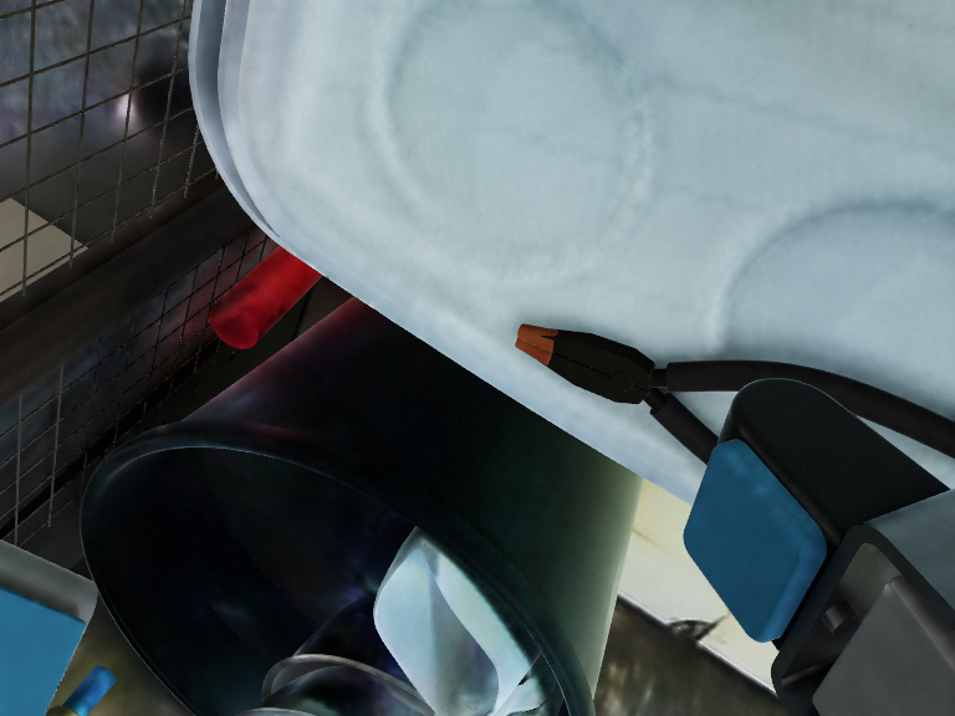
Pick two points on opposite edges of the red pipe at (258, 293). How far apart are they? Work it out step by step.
Physical size ≈ 7.0 cm
Opposite edges: (243, 278), (282, 317)
Size in pixels = √((282 - 243)² + (317 - 278)²) = 55 px
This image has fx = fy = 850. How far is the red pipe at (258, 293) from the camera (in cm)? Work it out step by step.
Depth = focal length · physical size / size in pixels = 850 · 7.0 / 55 = 108.2 cm
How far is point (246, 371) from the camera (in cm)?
160.0
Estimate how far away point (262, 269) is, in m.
1.122
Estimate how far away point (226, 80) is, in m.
0.231
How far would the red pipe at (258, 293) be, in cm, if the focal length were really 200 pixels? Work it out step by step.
Depth = focal length · physical size / size in pixels = 200 · 7.0 / 55 = 25.5 cm
